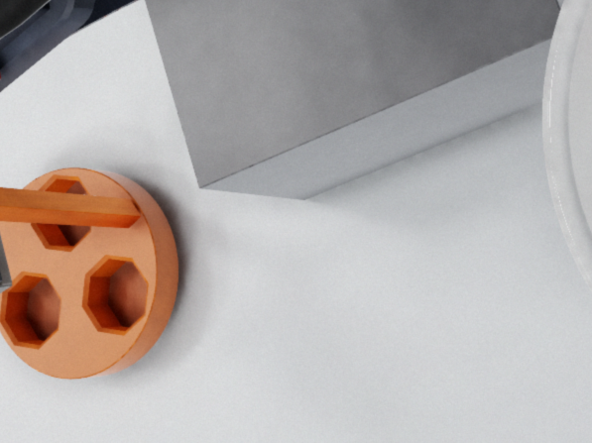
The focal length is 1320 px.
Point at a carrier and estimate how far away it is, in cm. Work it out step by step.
Location: (100, 289)
Edges: (82, 168), (84, 378)
Apparent size = √((84 - 82)² + (378 - 168)²) = 210 px
Real size ≈ 5.3 cm
Depth = focal length · real size / apparent size = 1320 · 5.3 / 210 = 33.3 cm
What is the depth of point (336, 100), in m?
0.265
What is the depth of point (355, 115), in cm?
26.3
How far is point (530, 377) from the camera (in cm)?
29.2
